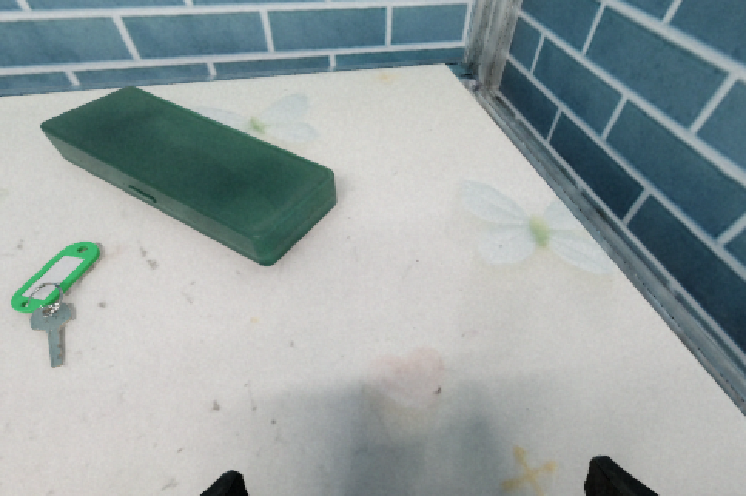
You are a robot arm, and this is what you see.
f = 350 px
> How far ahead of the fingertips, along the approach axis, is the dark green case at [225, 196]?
13.7 cm
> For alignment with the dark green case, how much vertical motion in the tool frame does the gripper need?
5.1 cm up
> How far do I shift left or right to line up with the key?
19.2 cm to the left
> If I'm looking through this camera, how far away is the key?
17.8 cm
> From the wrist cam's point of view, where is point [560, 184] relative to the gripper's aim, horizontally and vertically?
12.8 cm to the right; 4.5 cm up
